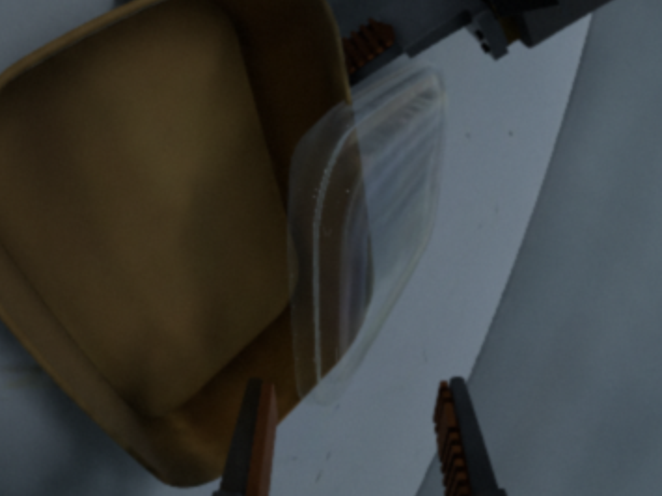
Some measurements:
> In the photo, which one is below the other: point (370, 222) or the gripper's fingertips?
the gripper's fingertips
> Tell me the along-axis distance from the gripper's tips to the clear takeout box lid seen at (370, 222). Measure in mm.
59 mm
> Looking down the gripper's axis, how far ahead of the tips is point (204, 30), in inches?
2.7 in
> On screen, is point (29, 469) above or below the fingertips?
below
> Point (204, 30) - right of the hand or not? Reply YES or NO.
NO
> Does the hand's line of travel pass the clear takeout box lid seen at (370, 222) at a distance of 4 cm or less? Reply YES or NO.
YES
